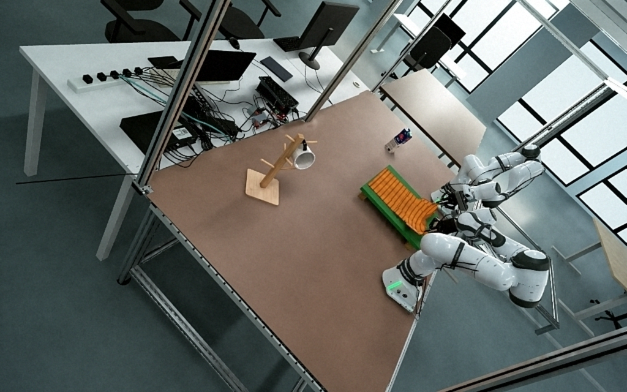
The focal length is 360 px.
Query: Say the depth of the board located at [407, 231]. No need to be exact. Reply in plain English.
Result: About 2.0 m from the camera.
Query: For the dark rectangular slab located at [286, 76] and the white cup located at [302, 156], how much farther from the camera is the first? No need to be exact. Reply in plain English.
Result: About 0.9 m further away.
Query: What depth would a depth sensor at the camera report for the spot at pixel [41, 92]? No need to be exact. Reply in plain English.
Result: About 1.5 m.
